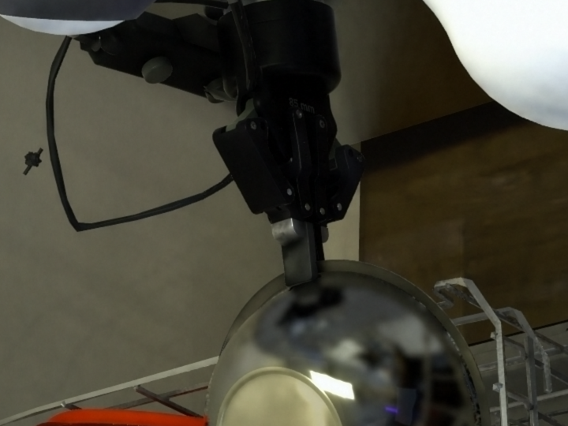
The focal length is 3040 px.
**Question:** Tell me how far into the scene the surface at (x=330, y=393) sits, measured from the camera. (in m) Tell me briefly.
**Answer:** 1.77 meters from the camera.

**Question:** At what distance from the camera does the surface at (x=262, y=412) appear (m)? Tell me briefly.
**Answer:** Around 1.80 meters.

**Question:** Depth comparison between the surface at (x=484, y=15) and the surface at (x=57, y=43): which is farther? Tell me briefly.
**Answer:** the surface at (x=57, y=43)

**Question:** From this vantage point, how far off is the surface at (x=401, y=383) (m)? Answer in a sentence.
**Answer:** The depth is 1.78 meters.

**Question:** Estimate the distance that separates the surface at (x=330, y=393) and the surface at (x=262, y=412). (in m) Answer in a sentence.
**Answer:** It's about 0.05 meters.

